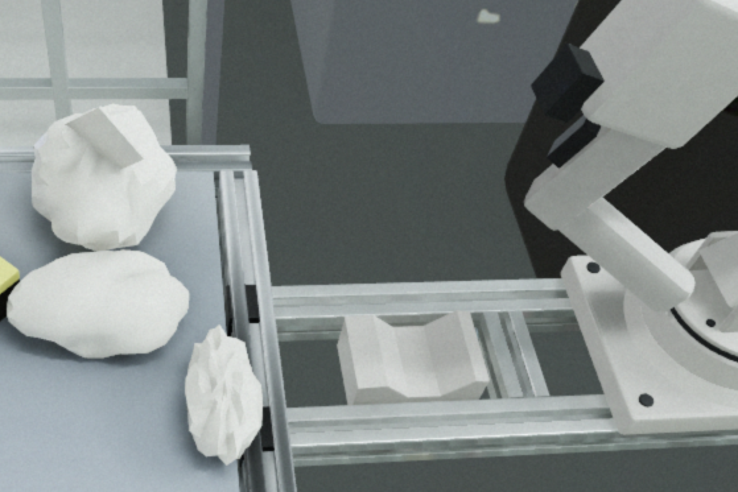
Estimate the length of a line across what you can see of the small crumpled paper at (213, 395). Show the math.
Real size ~ 4.6 cm
Endpoints: (186, 398), (261, 390)
Apparent size = sqrt((261 - 186)**2 + (398 - 390)**2) = 75 px
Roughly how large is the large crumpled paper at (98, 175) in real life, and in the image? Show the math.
Real size ~ 9.9 cm
Endpoints: (60, 119), (141, 240)
Apparent size = sqrt((141 - 60)**2 + (240 - 119)**2) = 146 px
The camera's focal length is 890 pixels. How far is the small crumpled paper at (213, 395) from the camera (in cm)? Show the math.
Distance from the camera = focal length * real size / apparent size = 890 * 4.6 / 75 = 54.6 cm
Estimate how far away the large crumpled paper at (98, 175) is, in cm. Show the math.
Distance from the camera = focal length * real size / apparent size = 890 * 9.9 / 146 = 60.3 cm
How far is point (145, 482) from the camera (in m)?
0.546
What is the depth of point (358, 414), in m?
0.588
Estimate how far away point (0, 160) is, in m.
0.701
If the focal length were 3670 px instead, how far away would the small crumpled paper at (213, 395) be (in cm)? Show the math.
Distance from the camera = focal length * real size / apparent size = 3670 * 4.6 / 75 = 225.1 cm
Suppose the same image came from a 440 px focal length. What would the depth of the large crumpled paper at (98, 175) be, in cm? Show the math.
Distance from the camera = focal length * real size / apparent size = 440 * 9.9 / 146 = 29.8 cm
